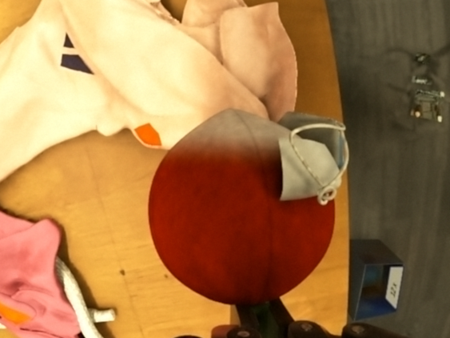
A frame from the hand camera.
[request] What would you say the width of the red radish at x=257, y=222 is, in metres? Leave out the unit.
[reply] 0.070
